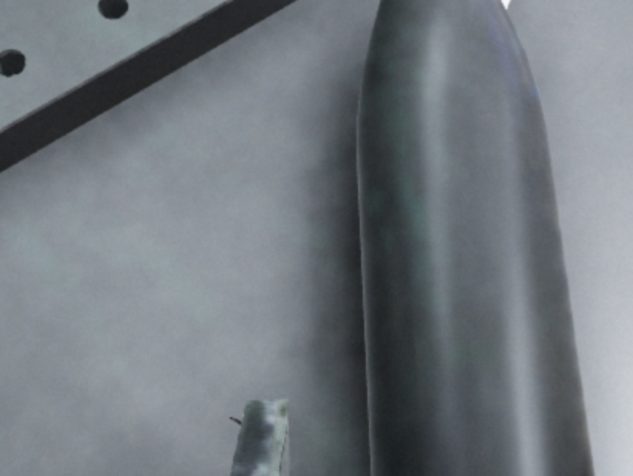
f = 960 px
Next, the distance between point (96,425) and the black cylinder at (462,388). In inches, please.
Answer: 2.9
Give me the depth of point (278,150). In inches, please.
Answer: 8.5
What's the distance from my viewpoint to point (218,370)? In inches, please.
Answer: 7.7
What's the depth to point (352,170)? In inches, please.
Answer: 8.5
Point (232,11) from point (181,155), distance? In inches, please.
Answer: 1.4
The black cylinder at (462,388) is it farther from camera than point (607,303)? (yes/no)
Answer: no
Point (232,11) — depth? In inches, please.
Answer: 8.4
